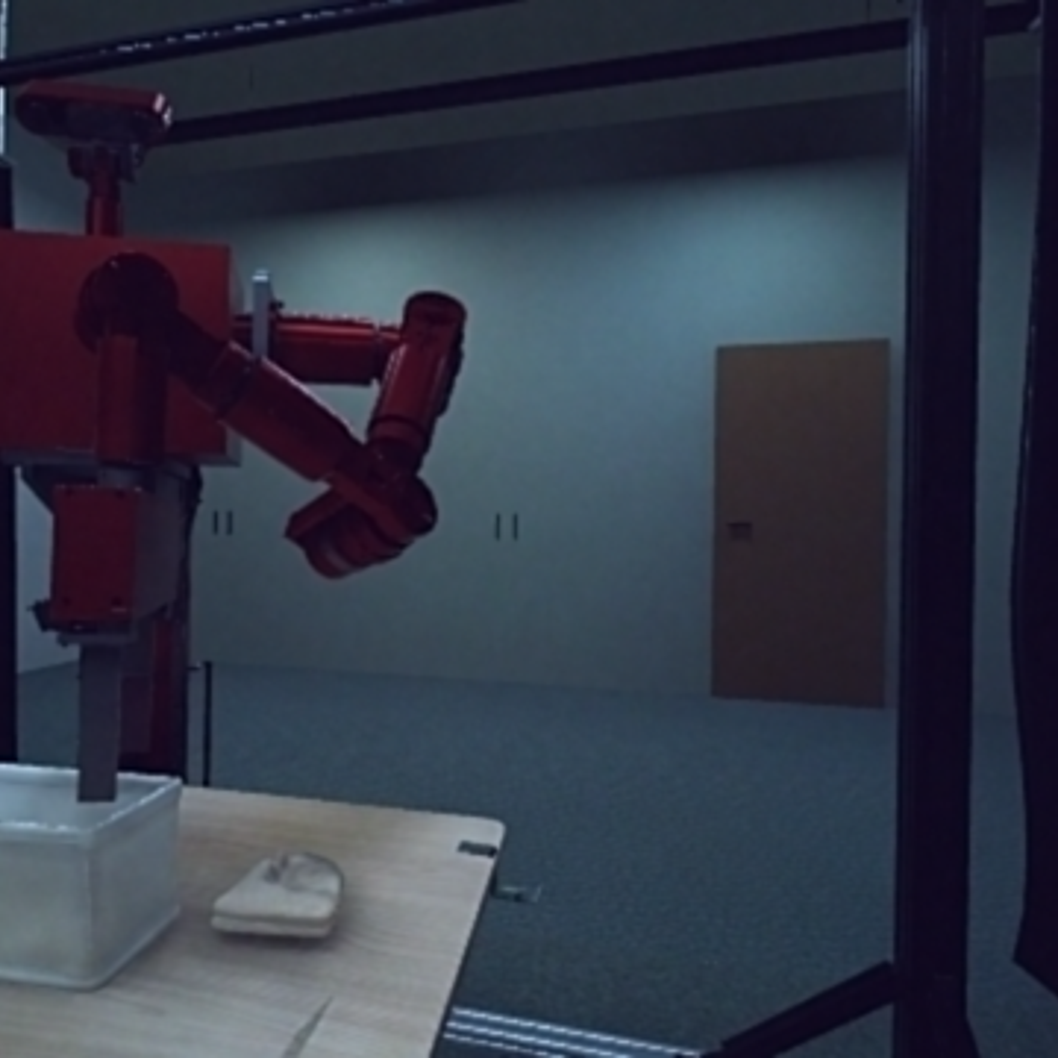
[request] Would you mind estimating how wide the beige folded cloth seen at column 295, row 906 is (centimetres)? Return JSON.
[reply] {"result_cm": 7.9}
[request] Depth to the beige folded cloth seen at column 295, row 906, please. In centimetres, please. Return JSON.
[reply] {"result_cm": 51.6}
